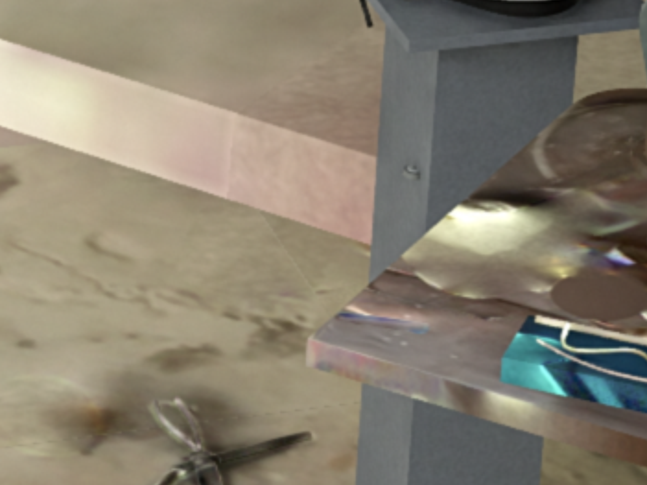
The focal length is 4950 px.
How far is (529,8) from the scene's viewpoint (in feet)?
14.15

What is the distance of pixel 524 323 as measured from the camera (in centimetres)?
383.9

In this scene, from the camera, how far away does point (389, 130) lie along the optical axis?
4.50 meters

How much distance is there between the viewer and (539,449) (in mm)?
4596

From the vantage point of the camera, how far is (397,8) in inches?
170.47

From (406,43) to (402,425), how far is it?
1.442ft

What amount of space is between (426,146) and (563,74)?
13.7cm

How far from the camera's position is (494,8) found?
14.166ft

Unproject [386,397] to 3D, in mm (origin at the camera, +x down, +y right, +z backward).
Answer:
(144, 58, -4596)

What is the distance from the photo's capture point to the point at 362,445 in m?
4.68

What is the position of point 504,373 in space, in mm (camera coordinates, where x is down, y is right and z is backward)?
(100, 139, -3797)

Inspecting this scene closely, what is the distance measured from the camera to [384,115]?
4511 mm
